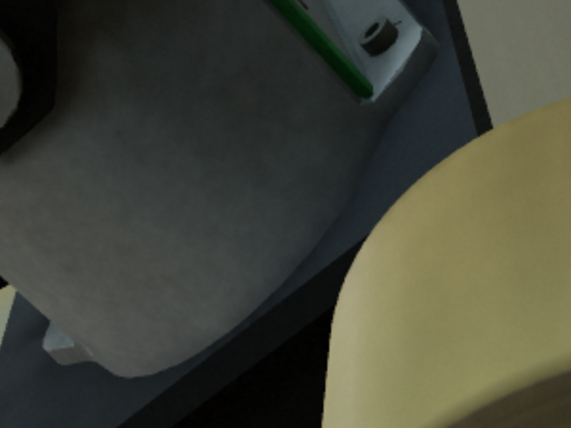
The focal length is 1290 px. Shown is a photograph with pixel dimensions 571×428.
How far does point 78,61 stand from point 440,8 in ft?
0.445

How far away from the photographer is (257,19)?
39.9cm

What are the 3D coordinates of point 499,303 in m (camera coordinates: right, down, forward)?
(0.023, 0.010, 0.140)

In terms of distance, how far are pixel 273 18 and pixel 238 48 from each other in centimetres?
1.6

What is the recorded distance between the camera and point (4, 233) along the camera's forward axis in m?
0.414

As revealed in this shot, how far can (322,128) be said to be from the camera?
0.403 meters

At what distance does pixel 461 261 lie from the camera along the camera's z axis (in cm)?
15.1

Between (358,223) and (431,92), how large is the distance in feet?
0.175

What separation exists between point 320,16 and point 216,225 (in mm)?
105

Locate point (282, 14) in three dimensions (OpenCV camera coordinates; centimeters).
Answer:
(-0.1, -6.2, 40.5)

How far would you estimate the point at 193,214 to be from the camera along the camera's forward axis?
39.2cm

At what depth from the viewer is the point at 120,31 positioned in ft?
1.248

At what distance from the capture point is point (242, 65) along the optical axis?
0.395 m

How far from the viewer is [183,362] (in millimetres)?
410

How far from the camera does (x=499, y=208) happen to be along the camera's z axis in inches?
6.03

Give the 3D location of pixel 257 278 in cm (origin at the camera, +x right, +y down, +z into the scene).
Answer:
(-0.8, 2.0, 39.6)
